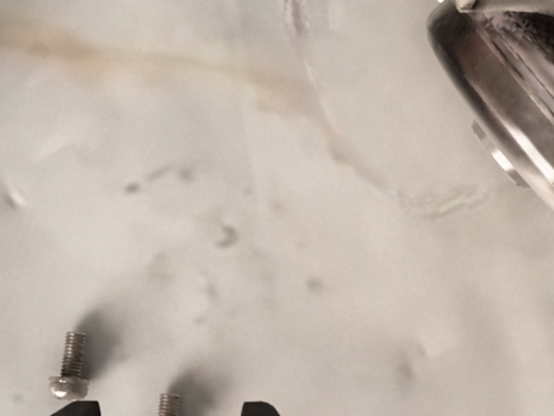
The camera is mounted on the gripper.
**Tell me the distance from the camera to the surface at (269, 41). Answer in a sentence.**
From the viewpoint of this photo, the surface at (269, 41) is 26.2 cm away.

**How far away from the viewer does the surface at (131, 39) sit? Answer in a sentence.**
The depth of the surface at (131, 39) is 26.3 cm.

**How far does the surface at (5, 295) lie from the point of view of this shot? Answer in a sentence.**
The surface at (5, 295) is at a depth of 26.5 cm.

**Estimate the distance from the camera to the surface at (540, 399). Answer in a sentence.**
Along the camera's viewing axis, the surface at (540, 399) is 26.1 cm out.

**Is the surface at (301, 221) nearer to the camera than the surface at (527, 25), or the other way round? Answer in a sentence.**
Of the two, the surface at (527, 25) and the surface at (301, 221), the one nearest the camera is the surface at (527, 25).

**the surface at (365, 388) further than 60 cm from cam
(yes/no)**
no

